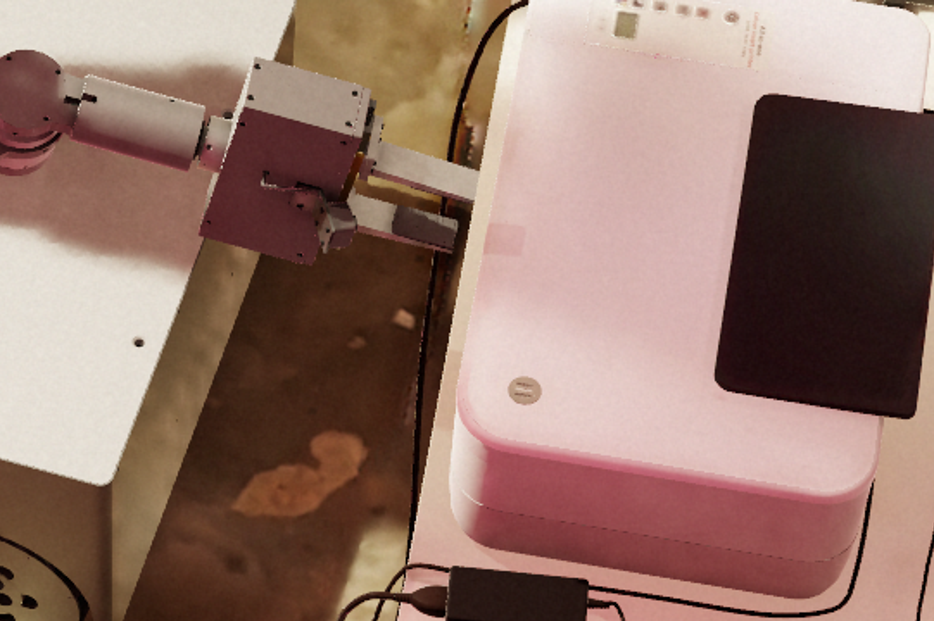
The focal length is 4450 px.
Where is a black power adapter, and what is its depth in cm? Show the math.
Location: (530, 601)
Opposite edges: (393, 596), (586, 616)
Apparent span = sqrt((586 - 393)^2 + (616 - 596)^2) = 194 px
Physical span: about 13.3 cm
Distance = focal length * physical span / apparent span = 4450 * 13.3 / 194 = 305.1 cm
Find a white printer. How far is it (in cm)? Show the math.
Location: (646, 371)
Opposite edges: (483, 243), (926, 317)
Apparent span = sqrt((926 - 483)^2 + (317 - 243)^2) = 449 px
Physical span: about 30.6 cm
Distance = focal length * physical span / apparent span = 4450 * 30.6 / 449 = 303.3 cm
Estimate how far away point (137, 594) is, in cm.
392.5
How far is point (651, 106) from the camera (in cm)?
312.8
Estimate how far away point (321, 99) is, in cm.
298.3
